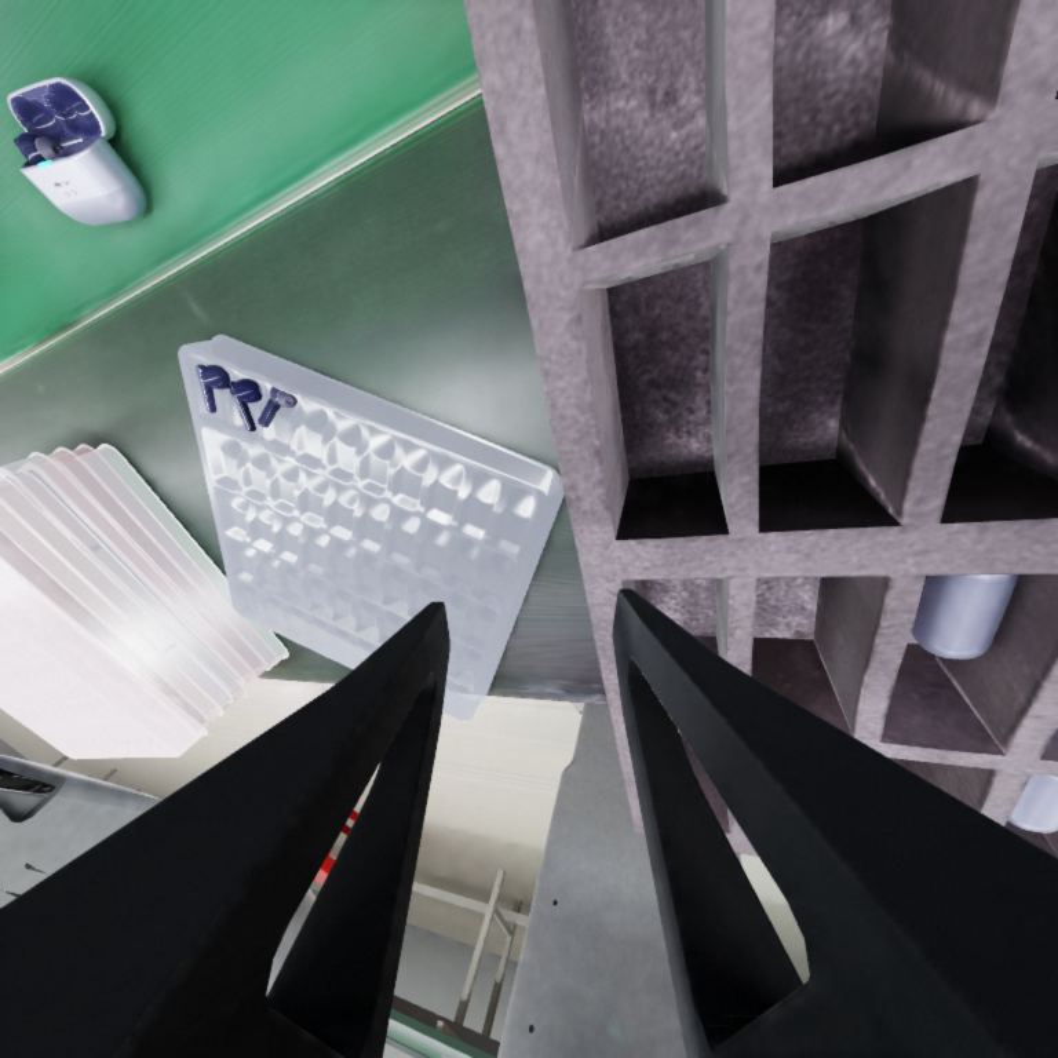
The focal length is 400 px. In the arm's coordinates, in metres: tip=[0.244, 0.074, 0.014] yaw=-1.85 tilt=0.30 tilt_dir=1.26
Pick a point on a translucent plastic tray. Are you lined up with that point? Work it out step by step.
Translucent plastic tray: pixel (447, 528)
Where the gripper would land: (587, 485)
Gap right in the picture ≈ -0.094 m
Gap up in the picture ≈ -0.067 m
Picture right, in the arm's axes = (cos(yaw), sin(yaw)) = (cos(-1.85), sin(-1.85)) = (-0.276, -0.961)
Picture up, in the arm's axes = (-sin(yaw), cos(yaw)) = (0.961, -0.276)
Move = gap right * picture right + gap up * picture up = -0.094 * (-0.276, -0.961) + (-0.067) * (0.961, -0.276) = (-0.038, 0.109) m
Target = tip + move = (0.244, 0.074) + (-0.038, 0.109) = (0.206, 0.183) m
Distance to move = sqrt((-0.038)^2 + 0.109^2) = 0.115 m
Lined up (within 0.02 m)? 0.115 >= 0.02, so no
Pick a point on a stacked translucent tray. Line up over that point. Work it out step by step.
Stacked translucent tray: pixel (212, 593)
Where the gripper would land: (587, 485)
Gap right in the picture ≈ -0.361 m
Gap up in the picture ≈ -0.187 m
Picture right, in the arm's axes = (cos(yaw), sin(yaw)) = (cos(-1.85), sin(-1.85)) = (-0.276, -0.961)
Picture up, in the arm's axes = (-sin(yaw), cos(yaw)) = (0.961, -0.276)
Move = gap right * picture right + gap up * picture up = -0.361 * (-0.276, -0.961) + (-0.187) * (0.961, -0.276) = (-0.080, 0.399) m
Target = tip + move = (0.244, 0.074) + (-0.080, 0.399) = (0.164, 0.473) m
Distance to move = sqrt((-0.080)^2 + 0.399^2) = 0.407 m
Lined up already (within 0.02 m)? 0.407 >= 0.02, so no
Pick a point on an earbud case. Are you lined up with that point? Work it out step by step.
Earbud case: pixel (94, 201)
Where the gripper would land: (587, 485)
Gap right in the picture ≈ -0.294 m
Gap up in the picture ≈ 0.106 m
Picture right, in the arm's axes = (cos(yaw), sin(yaw)) = (cos(-1.85), sin(-1.85)) = (-0.276, -0.961)
Picture up, in the arm's axes = (-sin(yaw), cos(yaw)) = (0.961, -0.276)
Move = gap right * picture right + gap up * picture up = -0.294 * (-0.276, -0.961) + 0.106 * (0.961, -0.276) = (0.183, 0.253) m
Target = tip + move = (0.244, 0.074) + (0.183, 0.253) = (0.427, 0.327) m
Distance to move = sqrt(0.183^2 + 0.253^2) = 0.312 m
Lined up (within 0.02 m)? 0.312 >= 0.02, so no
